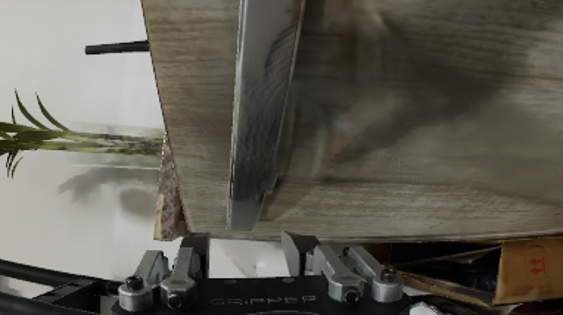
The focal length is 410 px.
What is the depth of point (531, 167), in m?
0.25
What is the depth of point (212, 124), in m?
0.22
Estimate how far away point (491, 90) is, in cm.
18.5
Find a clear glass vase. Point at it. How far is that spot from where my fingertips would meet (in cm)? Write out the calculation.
Where the fingertips would meet: pixel (245, 235), depth: about 22.9 cm
Clear glass vase: pixel (149, 146), depth: about 63.7 cm
Forward = object depth - fingertip depth = 63.7 - 22.9 = 40.8 cm
Right of the fingertips: about -14.4 cm
Down from the fingertips: about -3.4 cm
Straight-line distance = sqrt(forward^2 + right^2 + down^2) = sqrt(40.8^2 + (-14.4)^2 + (-3.4)^2) = 43.4 cm
